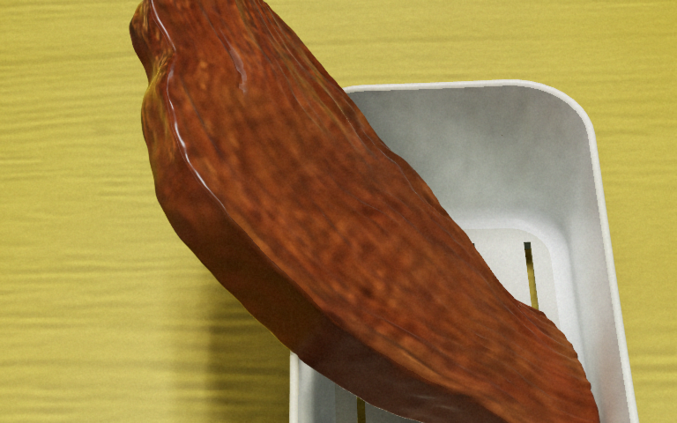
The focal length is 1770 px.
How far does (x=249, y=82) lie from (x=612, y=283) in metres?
0.089

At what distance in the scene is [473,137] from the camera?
43.3 centimetres

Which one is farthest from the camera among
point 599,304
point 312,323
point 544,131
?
point 544,131

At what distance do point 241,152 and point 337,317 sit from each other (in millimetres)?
41

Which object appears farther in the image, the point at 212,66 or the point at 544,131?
the point at 544,131

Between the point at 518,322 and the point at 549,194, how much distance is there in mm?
53

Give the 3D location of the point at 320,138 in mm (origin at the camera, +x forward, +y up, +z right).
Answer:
(387, 16, -4)

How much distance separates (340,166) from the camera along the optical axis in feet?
1.272

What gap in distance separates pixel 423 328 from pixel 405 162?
0.046 metres

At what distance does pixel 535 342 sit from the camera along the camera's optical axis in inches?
15.66

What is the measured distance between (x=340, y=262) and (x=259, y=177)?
2.5cm

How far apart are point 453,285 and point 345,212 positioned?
0.100ft

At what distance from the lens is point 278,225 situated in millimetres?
364

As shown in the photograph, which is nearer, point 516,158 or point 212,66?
point 212,66

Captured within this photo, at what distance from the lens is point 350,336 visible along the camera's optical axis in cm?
36.2

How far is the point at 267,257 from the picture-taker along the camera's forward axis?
356 mm

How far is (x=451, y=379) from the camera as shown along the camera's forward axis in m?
0.374

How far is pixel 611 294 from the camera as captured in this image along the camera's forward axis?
37.6 centimetres

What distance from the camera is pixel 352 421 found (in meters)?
0.409

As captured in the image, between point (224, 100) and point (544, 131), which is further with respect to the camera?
point (544, 131)

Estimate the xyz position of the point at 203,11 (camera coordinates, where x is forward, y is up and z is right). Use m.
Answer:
(0.391, 0.044, -0.030)

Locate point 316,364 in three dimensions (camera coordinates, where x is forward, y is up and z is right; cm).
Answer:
(36.8, -3.2, -0.5)

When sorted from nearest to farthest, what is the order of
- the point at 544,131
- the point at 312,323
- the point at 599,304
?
the point at 312,323, the point at 599,304, the point at 544,131
